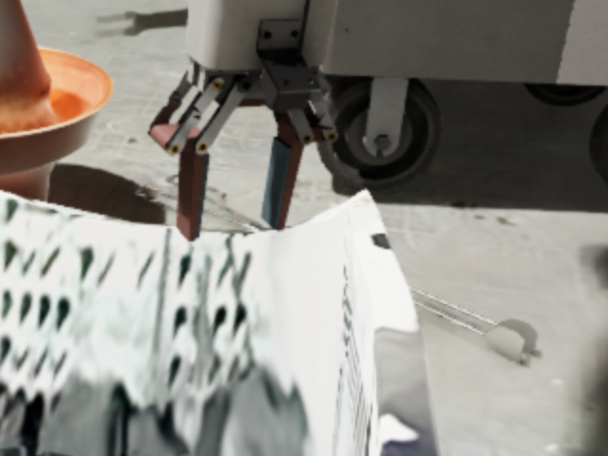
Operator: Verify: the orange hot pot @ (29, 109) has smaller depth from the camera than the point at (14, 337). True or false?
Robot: False.
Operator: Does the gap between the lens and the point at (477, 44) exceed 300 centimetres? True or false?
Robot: False.
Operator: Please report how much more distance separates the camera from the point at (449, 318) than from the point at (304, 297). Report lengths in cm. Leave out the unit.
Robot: 36.6
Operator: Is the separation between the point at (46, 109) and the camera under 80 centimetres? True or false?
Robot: False.
